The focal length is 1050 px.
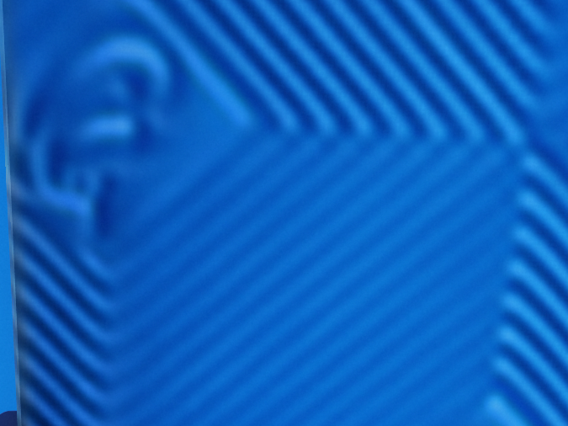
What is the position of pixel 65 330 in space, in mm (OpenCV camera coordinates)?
(-19, 10, 89)

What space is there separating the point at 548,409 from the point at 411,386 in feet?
0.040

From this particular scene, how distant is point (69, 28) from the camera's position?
82 mm

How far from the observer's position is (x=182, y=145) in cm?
8.4

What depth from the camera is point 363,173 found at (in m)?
0.084

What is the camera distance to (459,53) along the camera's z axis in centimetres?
8.2

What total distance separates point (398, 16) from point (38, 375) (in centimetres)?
4.3

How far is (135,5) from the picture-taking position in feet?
0.266

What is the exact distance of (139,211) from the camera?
0.281ft

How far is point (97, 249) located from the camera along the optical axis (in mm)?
87

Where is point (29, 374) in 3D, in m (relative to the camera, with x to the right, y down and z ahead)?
(-0.022, 0.014, 0.090)

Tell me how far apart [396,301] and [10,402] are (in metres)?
0.102

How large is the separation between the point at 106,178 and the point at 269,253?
0.015 meters

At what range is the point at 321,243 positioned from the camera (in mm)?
86

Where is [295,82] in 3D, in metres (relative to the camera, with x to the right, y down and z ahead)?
(0.001, -0.010, 0.082)

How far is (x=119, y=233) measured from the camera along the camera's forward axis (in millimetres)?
86
